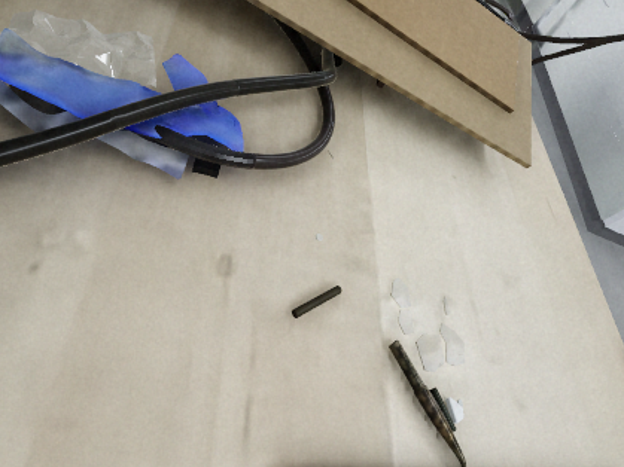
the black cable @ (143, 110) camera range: 5 in
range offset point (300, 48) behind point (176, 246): 3 in
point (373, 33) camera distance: 7 in
